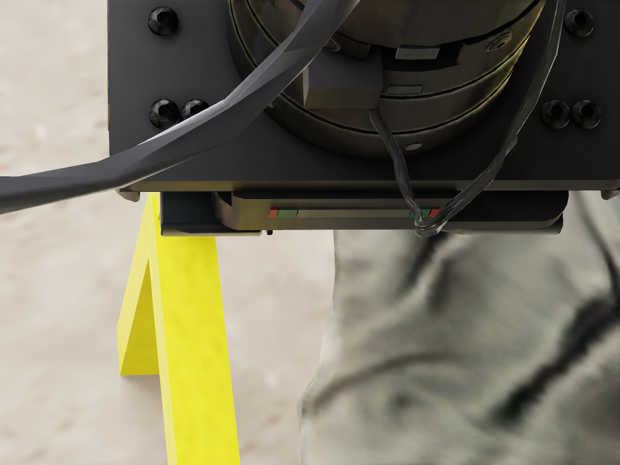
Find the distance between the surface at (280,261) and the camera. 109.8cm.
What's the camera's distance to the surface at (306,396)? 48.8cm.
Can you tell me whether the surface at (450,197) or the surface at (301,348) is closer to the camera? The surface at (450,197).
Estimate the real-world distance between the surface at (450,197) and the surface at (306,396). 9.6cm.
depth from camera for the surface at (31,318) 105.9cm.
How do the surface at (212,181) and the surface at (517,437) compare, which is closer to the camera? The surface at (212,181).
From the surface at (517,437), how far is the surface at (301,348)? 59.4cm.
